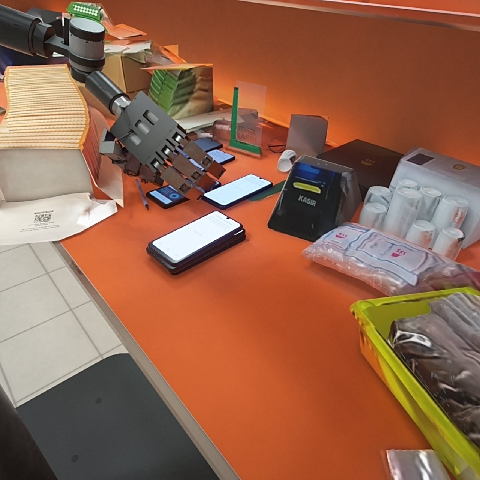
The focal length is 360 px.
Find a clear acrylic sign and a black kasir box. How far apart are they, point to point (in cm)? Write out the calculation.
Clear acrylic sign: pixel (251, 99), depth ≈ 93.1 cm
Black kasir box: pixel (311, 182), depth ≈ 68.6 cm
Gap in the image plane ≈ 27.4 cm
Depth gap = 93.1 - 68.6 = 24.5 cm
Distance = sqrt(gap in the image plane^2 + depth gap^2) = sqrt(27.4^2 + 24.5^2) = 36.8 cm
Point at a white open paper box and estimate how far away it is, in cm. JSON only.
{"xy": [72, 216], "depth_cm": 70.4}
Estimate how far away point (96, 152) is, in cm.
80.0
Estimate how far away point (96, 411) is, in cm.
81.6
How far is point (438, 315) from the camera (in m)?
0.469
